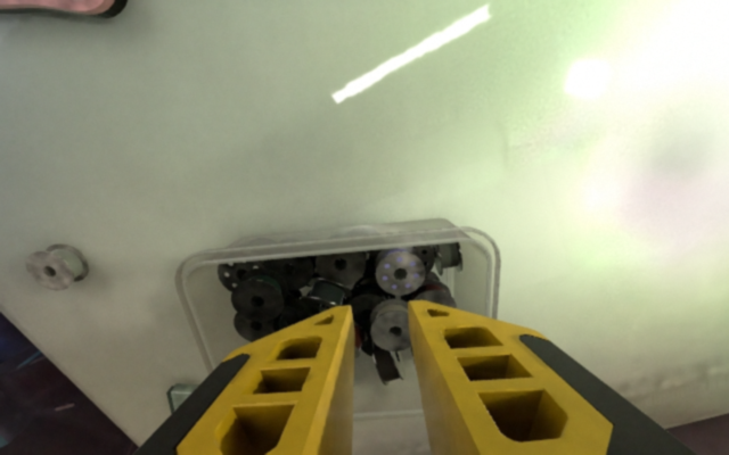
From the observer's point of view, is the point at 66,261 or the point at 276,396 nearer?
the point at 276,396

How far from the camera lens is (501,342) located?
2.47 inches

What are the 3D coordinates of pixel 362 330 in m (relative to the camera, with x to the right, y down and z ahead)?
(-0.001, 0.045, 0.129)

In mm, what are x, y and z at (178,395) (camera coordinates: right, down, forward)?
(-106, 96, 167)

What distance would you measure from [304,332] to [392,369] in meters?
0.070

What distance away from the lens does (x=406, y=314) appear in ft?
0.393

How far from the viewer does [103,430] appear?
79.3cm

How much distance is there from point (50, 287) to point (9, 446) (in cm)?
123.5

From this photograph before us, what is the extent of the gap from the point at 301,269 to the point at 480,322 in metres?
0.075

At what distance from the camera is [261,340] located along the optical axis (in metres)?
0.073

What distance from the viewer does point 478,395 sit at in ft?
0.160

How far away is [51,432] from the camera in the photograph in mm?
799

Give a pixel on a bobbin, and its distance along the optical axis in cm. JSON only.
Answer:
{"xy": [410, 265], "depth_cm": 12.3}

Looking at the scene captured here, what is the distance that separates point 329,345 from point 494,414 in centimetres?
3.6

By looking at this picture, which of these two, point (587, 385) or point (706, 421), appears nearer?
point (587, 385)

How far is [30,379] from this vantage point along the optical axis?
727 mm

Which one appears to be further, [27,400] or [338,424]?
[27,400]

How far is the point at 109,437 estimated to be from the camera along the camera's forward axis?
0.803 m
